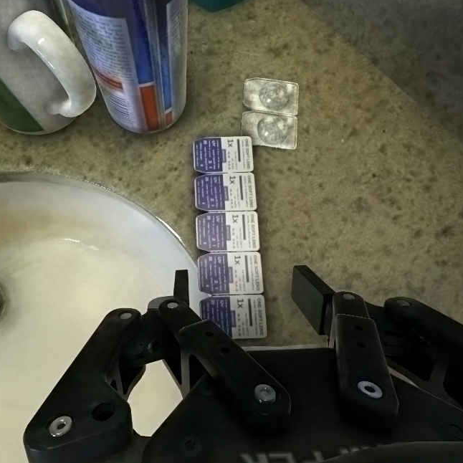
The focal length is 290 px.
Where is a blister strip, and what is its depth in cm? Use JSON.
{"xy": [226, 187], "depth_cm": 21.0}
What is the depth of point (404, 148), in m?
0.231
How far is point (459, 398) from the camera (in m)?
0.095
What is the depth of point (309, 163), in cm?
22.5
